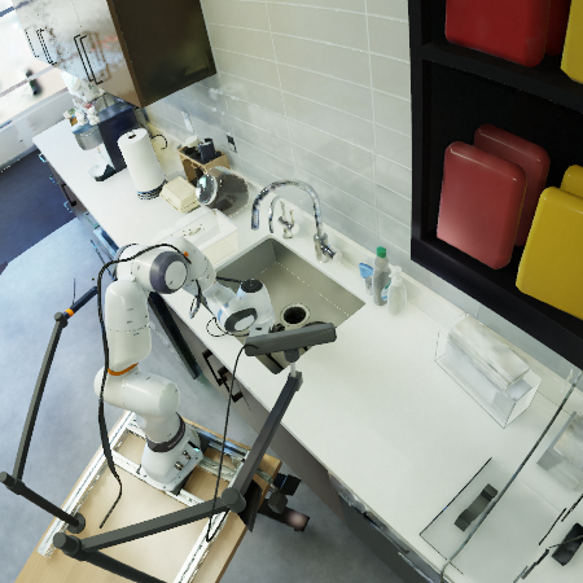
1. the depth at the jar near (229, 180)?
It's about 194 cm away.
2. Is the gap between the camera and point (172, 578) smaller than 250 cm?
yes
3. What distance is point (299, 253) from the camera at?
181 cm or so.
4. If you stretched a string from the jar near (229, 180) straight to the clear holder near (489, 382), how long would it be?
130 cm
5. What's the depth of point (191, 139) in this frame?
Close to 213 cm.
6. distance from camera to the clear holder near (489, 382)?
Depth: 116 cm.
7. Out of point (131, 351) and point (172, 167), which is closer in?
Point (131, 351).
